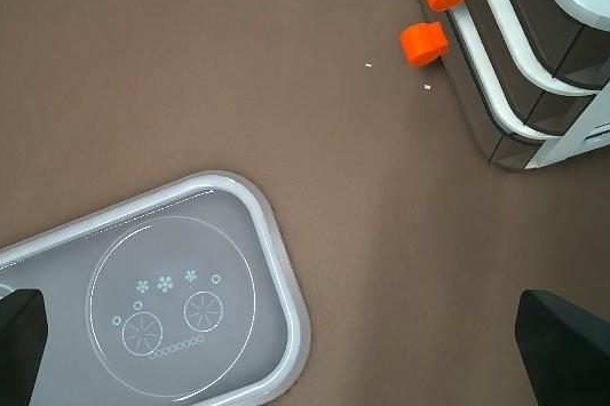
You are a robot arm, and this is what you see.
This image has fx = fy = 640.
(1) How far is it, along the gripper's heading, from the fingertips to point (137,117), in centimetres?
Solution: 24 cm
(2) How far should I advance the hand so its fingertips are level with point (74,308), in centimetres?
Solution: 18 cm
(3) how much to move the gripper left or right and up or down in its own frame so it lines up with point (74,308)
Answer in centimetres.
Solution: left: 10 cm / down: 12 cm
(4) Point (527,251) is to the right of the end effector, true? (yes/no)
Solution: yes
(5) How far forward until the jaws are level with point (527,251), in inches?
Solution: 6 in
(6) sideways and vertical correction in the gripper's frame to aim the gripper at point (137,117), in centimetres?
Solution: left: 7 cm / down: 4 cm
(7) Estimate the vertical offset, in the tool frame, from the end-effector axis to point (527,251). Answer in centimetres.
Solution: down: 8 cm
